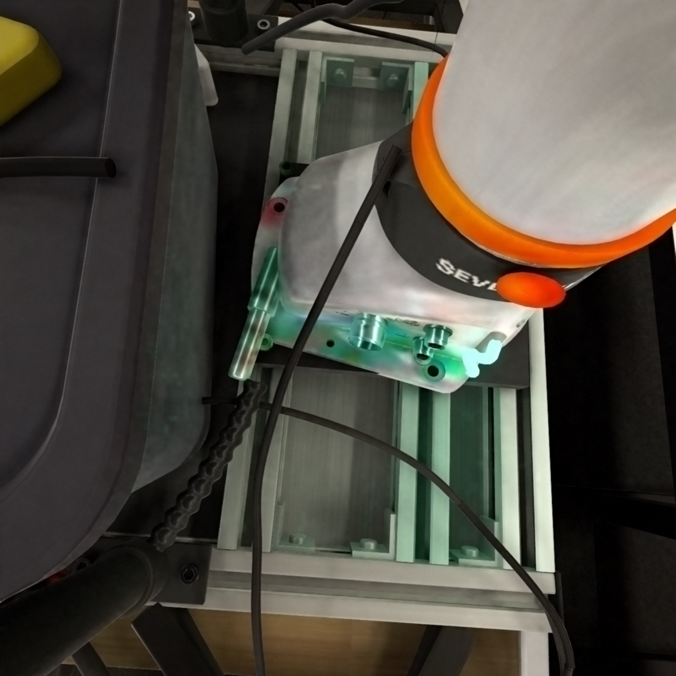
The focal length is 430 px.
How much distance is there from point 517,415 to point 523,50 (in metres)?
0.279

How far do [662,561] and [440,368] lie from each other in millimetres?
1084

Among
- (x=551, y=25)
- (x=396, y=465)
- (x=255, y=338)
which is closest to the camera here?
(x=551, y=25)

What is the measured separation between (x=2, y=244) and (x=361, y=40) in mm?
392

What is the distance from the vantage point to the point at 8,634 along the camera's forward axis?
14.7cm

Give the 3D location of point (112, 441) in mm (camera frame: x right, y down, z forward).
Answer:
(-71, 33, 136)

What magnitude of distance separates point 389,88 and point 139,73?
328 millimetres

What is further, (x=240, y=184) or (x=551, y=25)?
(x=240, y=184)

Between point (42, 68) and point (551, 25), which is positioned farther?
point (42, 68)

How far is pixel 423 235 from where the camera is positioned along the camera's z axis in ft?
0.683

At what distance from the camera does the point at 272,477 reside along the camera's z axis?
1.016ft

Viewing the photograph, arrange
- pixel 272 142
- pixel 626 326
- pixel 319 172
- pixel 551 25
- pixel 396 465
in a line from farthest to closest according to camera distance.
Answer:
1. pixel 626 326
2. pixel 272 142
3. pixel 396 465
4. pixel 319 172
5. pixel 551 25

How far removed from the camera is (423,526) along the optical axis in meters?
0.317

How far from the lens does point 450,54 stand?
0.542 ft

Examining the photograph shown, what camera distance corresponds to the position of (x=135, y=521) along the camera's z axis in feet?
1.070

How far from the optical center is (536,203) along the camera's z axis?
0.152 m

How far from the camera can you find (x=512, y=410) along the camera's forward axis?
0.329m

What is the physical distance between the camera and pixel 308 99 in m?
0.391

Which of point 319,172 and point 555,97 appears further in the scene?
point 319,172

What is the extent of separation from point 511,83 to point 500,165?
0.028m

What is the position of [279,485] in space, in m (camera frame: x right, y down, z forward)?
(-0.045, 0.113, 0.332)

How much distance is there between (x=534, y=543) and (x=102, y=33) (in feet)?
1.281

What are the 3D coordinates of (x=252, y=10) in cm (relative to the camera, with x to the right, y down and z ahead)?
(-8.3, -31.5, 41.4)
